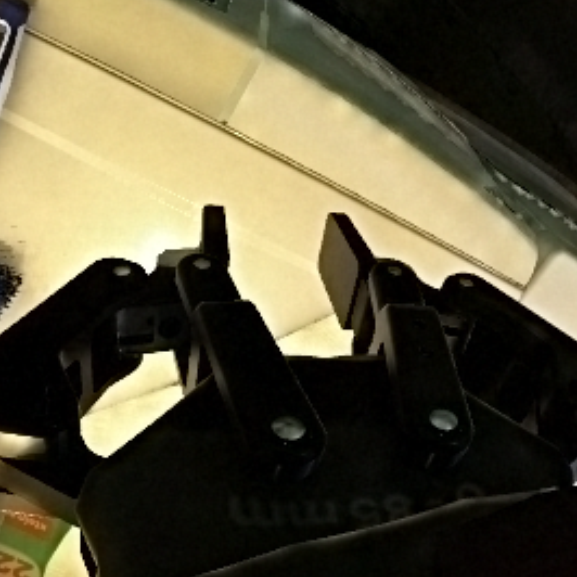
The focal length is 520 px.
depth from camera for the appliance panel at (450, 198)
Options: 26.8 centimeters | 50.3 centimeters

26.8 centimeters

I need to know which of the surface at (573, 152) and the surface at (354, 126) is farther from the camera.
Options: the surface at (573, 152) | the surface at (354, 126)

the surface at (573, 152)

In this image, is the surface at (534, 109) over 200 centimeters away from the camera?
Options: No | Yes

No

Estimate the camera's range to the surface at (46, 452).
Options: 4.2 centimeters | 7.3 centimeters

7.3 centimeters

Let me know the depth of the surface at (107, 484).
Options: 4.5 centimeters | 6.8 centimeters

6.8 centimeters

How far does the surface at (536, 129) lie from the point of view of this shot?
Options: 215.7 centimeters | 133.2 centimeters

133.2 centimeters

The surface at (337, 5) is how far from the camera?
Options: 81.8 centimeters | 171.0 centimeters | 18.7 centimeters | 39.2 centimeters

39.2 centimeters

